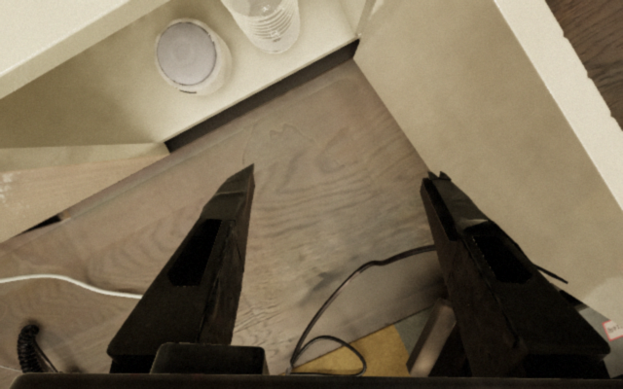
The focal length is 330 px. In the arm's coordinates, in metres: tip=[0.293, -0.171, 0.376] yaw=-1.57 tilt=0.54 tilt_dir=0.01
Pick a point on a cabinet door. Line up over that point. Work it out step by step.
Cabinet door: pixel (48, 173)
Going straight down, the gripper lands at: (324, 146)
Offset right in the image ≈ -0.226 m
Offset up in the image ≈ -0.013 m
Image right, in the arm's axes = (cos(yaw), sin(yaw)) = (cos(-1.57), sin(-1.57)) = (0.001, -1.000)
Image up, in the arm's axes = (-sin(yaw), cos(yaw)) = (1.000, 0.001)
Move = offset right × image right + offset up × image up = -0.226 × (0.001, -1.000) + (-0.013) × (1.000, 0.001) = (-0.013, 0.226) m
Goal = tip + move = (0.293, -0.171) + (-0.013, 0.226) = (0.280, 0.055) m
Length of the move = √((-0.013)² + 0.226²) = 0.226 m
Lined up before moving (within 0.02 m)? 0.226 ≥ 0.02, so no
